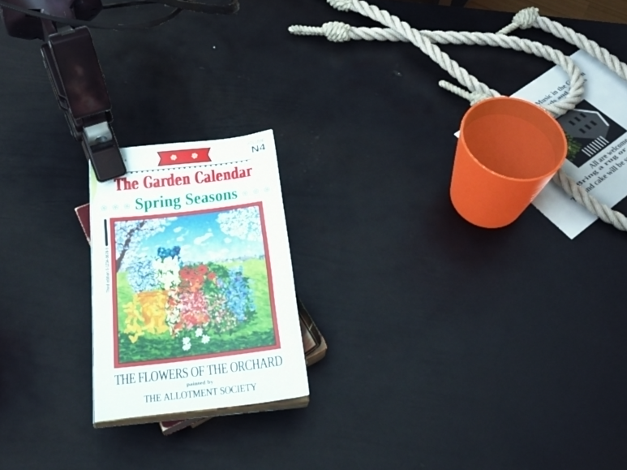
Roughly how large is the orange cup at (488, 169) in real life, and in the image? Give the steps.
Physical size ≈ 9.9 cm
Opposite edges: (456, 209), (540, 107)
Size in pixels = √((540 - 456)² + (209 - 107)²) = 132 px
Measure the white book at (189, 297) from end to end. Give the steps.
Physical size ≈ 19.3 cm
Opposite edges: (174, 143), (201, 417)
Size in pixels = √((201 - 174)² + (417 - 143)²) = 275 px
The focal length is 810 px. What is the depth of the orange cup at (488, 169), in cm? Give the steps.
Distance from the camera = focal length × physical size / size in pixels = 810 × 9.9 / 132 = 60.8 cm
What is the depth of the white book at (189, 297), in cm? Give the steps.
Distance from the camera = focal length × physical size / size in pixels = 810 × 19.3 / 275 = 56.8 cm
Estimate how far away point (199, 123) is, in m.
0.685
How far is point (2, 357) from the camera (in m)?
0.559
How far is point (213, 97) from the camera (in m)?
0.703
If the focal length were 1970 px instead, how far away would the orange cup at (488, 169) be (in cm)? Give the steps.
Distance from the camera = focal length × physical size / size in pixels = 1970 × 9.9 / 132 = 147.8 cm
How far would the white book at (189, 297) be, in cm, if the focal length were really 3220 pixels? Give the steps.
Distance from the camera = focal length × physical size / size in pixels = 3220 × 19.3 / 275 = 226.0 cm
